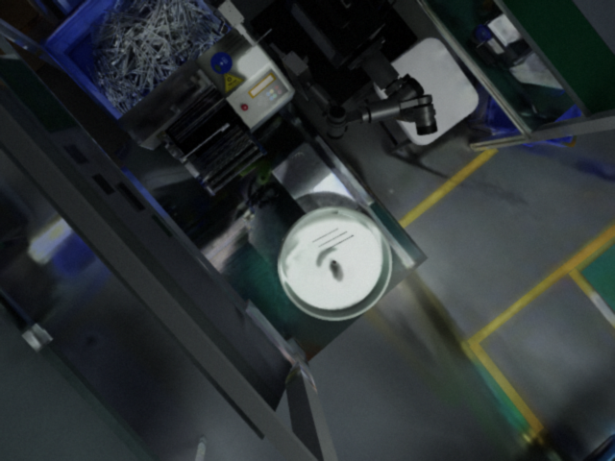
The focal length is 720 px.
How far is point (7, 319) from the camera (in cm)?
251.5
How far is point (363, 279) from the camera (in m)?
2.572
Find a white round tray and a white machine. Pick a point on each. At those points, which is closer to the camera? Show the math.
White round tray: pixel (312, 271), depth ~ 255.7 cm
White machine: pixel (196, 111), depth ~ 227.9 cm
Comparison: 227.9 < 255.7
Closer to the camera: white machine
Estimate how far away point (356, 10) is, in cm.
235.3
